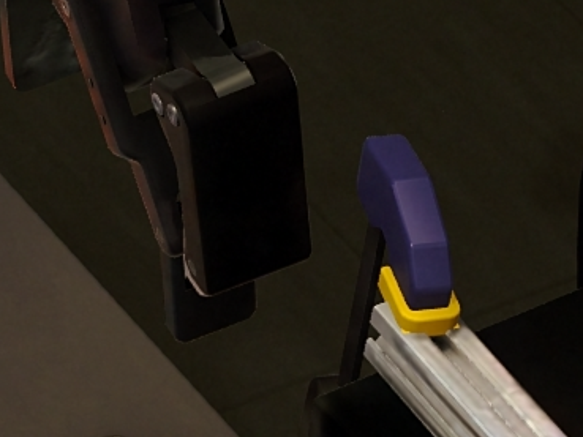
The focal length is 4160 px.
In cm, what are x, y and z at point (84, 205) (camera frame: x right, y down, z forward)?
(-14.1, -0.9, 283.5)

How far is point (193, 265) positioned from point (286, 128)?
4.4 centimetres

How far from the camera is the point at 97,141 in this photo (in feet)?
9.479

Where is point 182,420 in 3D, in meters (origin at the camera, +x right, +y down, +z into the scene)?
(-0.035, 0.066, 1.351)

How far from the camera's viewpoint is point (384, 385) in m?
1.477

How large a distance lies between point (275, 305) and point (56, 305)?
140.3 centimetres

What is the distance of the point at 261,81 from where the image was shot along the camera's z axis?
2.974ft

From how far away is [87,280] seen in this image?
54.97 inches

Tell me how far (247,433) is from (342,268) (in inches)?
7.19

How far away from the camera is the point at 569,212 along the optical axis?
114.30 inches

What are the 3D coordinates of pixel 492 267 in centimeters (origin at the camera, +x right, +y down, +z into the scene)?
(13.7, 3.3, 284.7)

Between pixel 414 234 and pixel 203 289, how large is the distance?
0.523 metres

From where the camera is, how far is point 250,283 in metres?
0.986

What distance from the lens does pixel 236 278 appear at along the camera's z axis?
0.937 metres

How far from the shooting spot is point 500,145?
2.948m

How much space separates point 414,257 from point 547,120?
60.25 inches

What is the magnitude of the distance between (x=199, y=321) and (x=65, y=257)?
420mm

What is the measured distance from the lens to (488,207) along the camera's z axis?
9.497ft
